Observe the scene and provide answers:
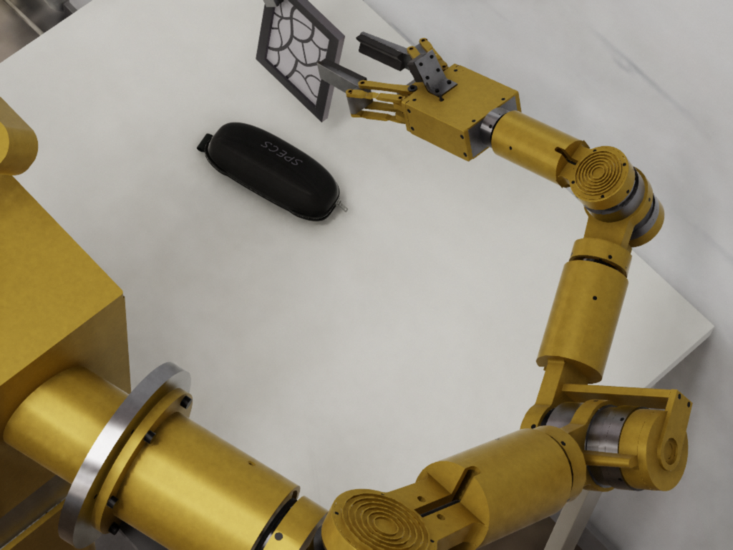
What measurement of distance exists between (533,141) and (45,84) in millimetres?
674

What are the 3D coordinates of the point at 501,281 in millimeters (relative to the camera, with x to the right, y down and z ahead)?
(156, 7, 2302)

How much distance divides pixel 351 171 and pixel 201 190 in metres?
0.178

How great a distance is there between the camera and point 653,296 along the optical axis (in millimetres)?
2309

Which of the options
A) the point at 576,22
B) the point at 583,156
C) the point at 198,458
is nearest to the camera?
the point at 198,458

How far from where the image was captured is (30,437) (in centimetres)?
167.1

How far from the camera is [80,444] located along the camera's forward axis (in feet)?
5.437

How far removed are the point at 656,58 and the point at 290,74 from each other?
465mm

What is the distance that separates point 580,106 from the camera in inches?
87.89

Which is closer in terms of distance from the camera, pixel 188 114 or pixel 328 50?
pixel 328 50

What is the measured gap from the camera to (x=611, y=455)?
181.2 cm

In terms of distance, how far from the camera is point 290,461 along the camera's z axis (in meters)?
2.177

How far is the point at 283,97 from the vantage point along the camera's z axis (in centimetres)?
239.7

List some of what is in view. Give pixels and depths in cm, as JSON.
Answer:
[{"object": "black glasses case", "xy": [270, 170], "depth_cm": 228.4}]

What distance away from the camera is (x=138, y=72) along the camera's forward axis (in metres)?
2.396

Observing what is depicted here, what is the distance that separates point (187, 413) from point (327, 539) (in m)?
0.196

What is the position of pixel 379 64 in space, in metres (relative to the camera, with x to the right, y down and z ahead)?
(0.016, -0.256, 2.430)

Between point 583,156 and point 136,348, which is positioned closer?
point 583,156
